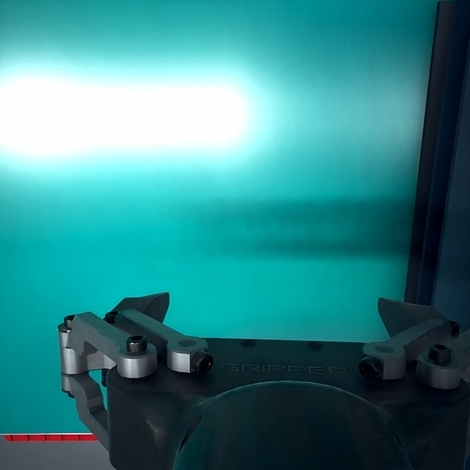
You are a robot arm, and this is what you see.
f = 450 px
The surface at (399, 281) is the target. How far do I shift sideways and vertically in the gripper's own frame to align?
Move the gripper 10.0 cm to the right and 2.4 cm down.
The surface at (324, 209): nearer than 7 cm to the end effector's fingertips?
No.
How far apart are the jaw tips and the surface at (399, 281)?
Looks like 15.2 cm.
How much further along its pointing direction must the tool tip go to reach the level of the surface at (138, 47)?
Still 7.9 cm.
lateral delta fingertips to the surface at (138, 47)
Probably 8.5 cm to the left.
